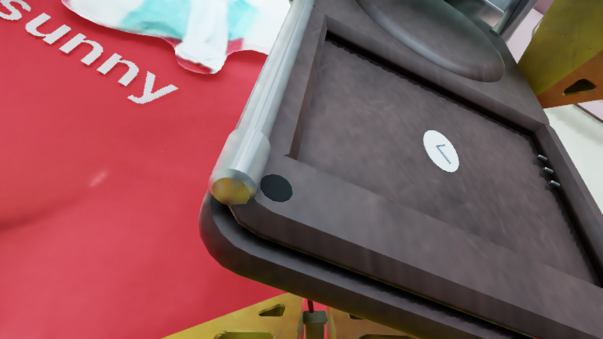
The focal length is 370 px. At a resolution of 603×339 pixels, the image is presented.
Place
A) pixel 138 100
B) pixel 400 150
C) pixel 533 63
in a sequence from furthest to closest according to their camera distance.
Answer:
pixel 138 100
pixel 533 63
pixel 400 150

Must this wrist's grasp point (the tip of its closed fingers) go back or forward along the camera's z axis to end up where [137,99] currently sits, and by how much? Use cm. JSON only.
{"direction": "forward", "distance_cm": 8.1}

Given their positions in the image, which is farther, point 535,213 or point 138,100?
point 138,100

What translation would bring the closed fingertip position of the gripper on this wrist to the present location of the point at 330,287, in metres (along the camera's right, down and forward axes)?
(0.000, -0.023, -0.053)

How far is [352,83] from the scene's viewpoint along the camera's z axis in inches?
2.73

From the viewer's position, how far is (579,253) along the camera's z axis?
6.3 cm

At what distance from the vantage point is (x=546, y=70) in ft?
0.33

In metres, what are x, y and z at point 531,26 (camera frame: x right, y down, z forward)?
(0.282, -0.176, 0.453)

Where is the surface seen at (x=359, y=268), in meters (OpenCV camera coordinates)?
(0.006, 0.011, 0.039)

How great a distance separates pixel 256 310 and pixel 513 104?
0.242ft

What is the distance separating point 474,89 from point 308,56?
0.138ft

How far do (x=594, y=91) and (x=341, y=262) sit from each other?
9.7cm

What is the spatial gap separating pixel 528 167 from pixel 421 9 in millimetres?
47

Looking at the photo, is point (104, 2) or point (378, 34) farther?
point (104, 2)

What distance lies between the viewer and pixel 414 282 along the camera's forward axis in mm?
40

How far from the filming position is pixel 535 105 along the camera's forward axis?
9.0 cm

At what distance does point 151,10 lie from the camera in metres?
0.20

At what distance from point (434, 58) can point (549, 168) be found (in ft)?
0.11

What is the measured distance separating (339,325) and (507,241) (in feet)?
0.11

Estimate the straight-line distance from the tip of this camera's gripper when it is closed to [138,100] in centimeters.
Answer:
13.2

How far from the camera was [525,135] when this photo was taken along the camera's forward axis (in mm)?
86

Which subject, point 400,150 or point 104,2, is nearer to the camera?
point 400,150

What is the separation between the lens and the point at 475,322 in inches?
1.73

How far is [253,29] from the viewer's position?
0.22m

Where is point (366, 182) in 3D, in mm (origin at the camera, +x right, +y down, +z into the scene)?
(9, 2, 52)

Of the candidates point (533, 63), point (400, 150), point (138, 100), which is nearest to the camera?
point (400, 150)

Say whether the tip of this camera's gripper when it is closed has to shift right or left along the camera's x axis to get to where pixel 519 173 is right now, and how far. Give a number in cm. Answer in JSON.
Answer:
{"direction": "right", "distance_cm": 4.0}
